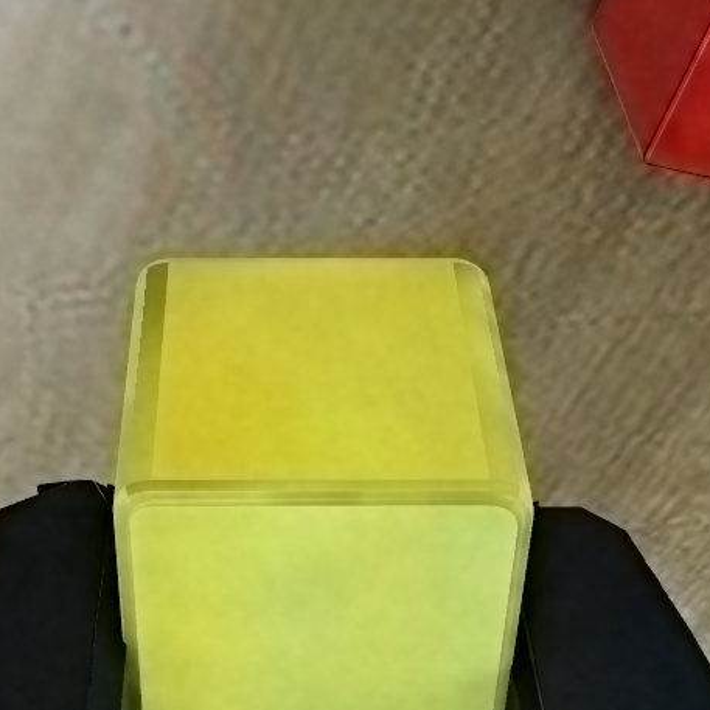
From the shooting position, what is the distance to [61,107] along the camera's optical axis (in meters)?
0.193

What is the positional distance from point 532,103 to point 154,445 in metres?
0.102

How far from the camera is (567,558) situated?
12.9cm

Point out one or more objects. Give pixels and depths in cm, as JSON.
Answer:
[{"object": "yellow rectangular block", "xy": [327, 636], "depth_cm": 11.6}]

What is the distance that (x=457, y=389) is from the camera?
0.379 ft

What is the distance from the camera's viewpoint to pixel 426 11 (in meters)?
0.188

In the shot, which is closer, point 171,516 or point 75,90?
point 171,516

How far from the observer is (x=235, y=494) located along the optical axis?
0.107m

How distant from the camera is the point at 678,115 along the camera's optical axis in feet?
0.534

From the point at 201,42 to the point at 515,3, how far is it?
3.9cm

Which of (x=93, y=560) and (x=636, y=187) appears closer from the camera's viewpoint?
(x=93, y=560)

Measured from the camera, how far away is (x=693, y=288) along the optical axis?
219mm

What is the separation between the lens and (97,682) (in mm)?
113

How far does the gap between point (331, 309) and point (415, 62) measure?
7.8 cm

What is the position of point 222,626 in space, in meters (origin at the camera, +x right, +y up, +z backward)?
(-0.010, -0.020, -0.115)

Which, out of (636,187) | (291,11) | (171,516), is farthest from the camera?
(636,187)

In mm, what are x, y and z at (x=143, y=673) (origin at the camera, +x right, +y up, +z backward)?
(-16, -24, -118)

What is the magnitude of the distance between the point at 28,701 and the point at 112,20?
0.324 ft
